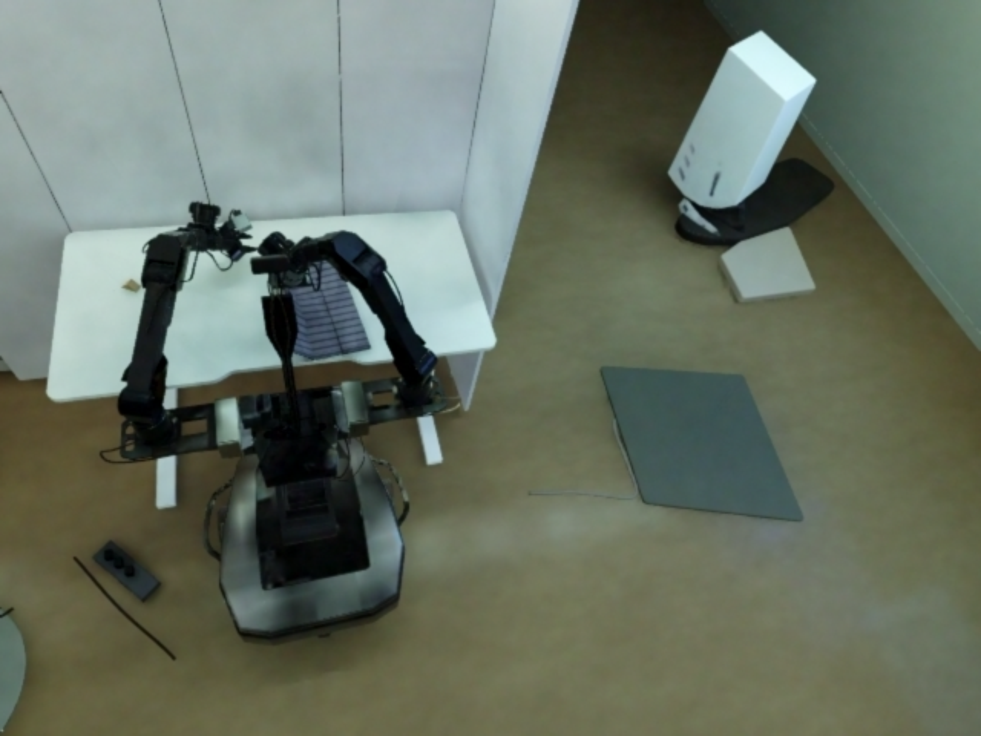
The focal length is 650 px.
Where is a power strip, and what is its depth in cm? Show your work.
Location: (111, 558)
Endpoints: (101, 548), (153, 593)
Apparent size = sqrt((153 - 101)**2 + (593 - 548)**2) = 69 px
True size ~ 23.4 cm
Depth = focal length * true size / apparent size = 650 * 23.4 / 69 = 220.4 cm
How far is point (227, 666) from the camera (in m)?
2.033
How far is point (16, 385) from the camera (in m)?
2.444
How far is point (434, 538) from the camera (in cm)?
236.8
